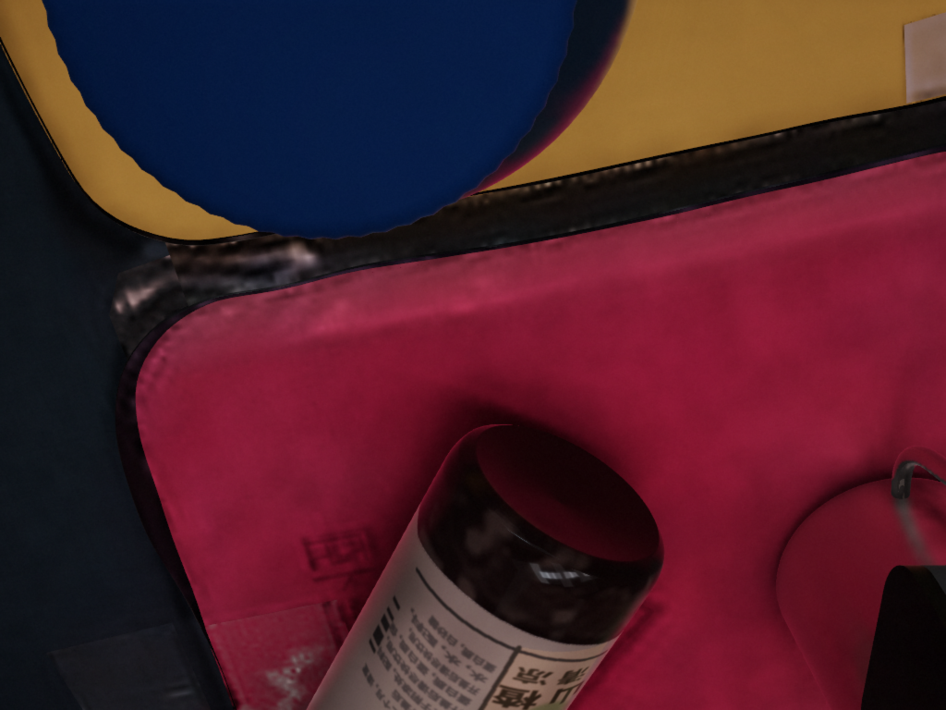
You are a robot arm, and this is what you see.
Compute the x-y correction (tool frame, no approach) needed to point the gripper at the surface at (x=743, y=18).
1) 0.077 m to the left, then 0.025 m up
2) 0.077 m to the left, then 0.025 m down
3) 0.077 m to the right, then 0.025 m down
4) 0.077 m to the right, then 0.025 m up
4
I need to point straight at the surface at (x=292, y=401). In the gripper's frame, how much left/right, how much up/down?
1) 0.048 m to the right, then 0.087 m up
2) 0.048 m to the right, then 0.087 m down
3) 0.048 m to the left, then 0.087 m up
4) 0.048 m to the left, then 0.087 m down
4
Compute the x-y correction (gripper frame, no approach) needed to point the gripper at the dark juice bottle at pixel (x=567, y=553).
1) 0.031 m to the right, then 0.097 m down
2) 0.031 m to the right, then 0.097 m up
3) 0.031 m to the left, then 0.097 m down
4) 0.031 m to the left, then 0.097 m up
1
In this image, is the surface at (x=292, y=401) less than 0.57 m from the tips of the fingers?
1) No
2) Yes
2
